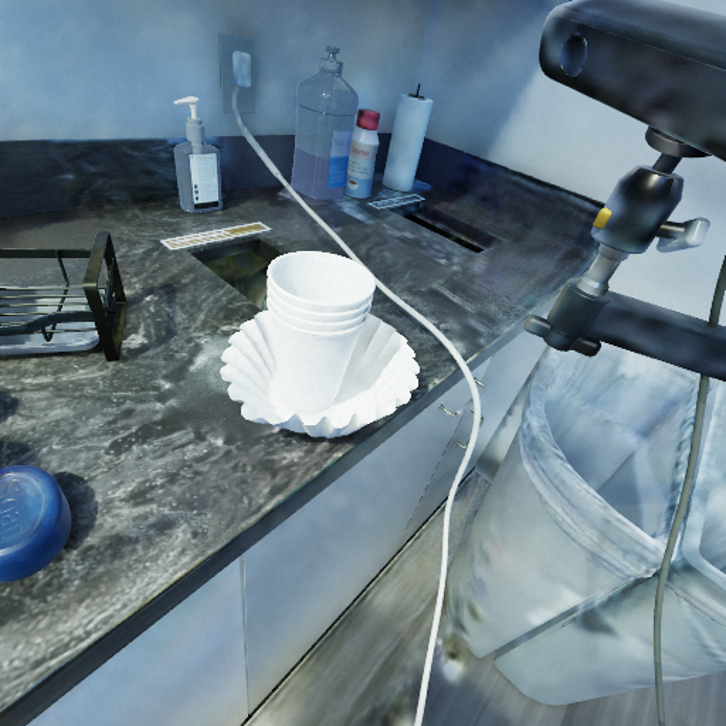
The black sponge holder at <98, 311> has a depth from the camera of 35.7 cm.
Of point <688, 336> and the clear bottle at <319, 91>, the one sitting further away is the clear bottle at <319, 91>.
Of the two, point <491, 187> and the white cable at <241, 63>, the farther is point <491, 187>.
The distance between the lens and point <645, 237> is 18.5 cm.
